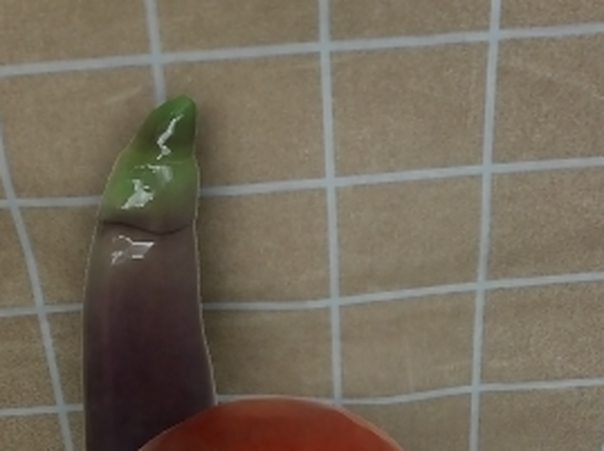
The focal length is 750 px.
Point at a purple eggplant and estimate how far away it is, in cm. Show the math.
Pixel: (133, 405)
Endpoints: (83, 304), (199, 296)
Apparent span = sqrt((199 - 83)^2 + (304 - 296)^2) = 116 px
Actual span ≈ 3.3 cm
Distance = focal length * actual span / apparent span = 750 * 3.3 / 116 = 21.3 cm
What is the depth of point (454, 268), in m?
0.24
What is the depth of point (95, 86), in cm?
21.3
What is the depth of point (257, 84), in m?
0.21
